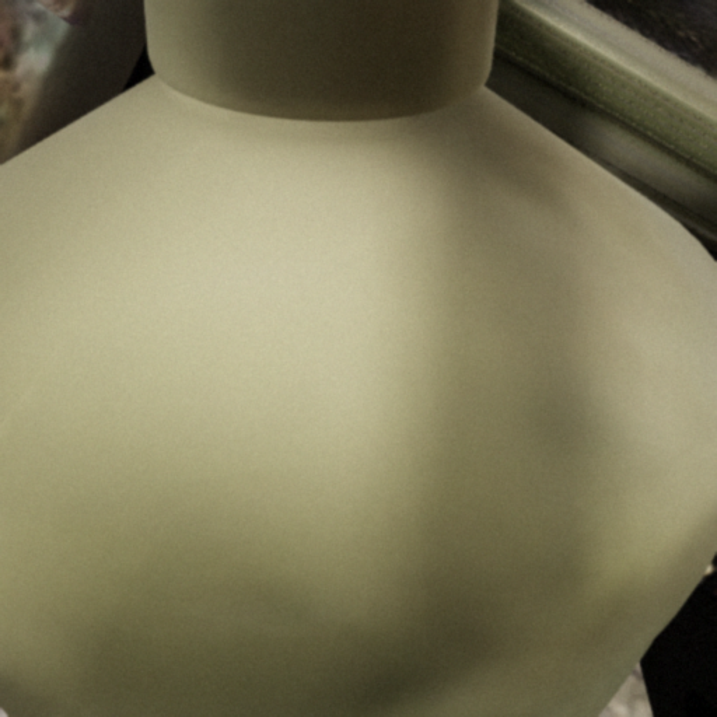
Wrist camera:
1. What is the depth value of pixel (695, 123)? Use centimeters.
18.1
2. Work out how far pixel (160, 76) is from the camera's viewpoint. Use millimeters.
61
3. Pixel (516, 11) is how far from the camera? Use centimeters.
17.6
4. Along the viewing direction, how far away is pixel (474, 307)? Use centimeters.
5.4
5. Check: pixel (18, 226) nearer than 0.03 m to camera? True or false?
False.
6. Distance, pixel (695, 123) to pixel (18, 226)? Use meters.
0.162
